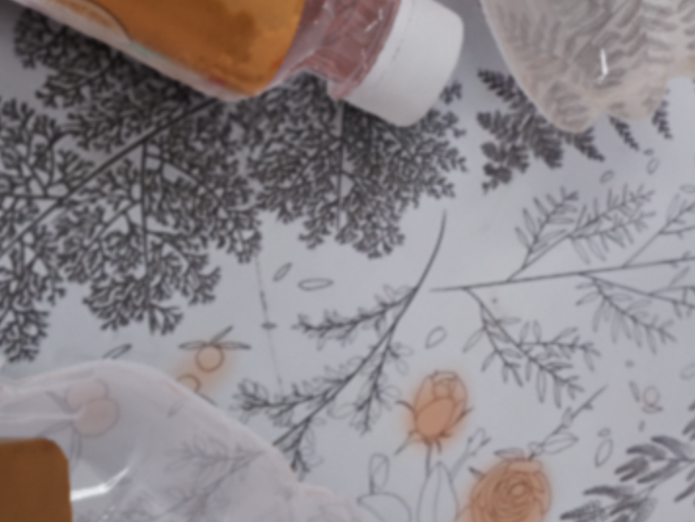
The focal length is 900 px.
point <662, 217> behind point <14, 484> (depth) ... 0.208 meters
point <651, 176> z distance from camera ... 0.270 meters
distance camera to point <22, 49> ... 0.210 meters
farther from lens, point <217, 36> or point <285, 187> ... point <285, 187>
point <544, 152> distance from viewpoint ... 0.257 meters
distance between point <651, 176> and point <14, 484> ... 0.239 meters
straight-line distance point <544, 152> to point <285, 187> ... 0.078 meters
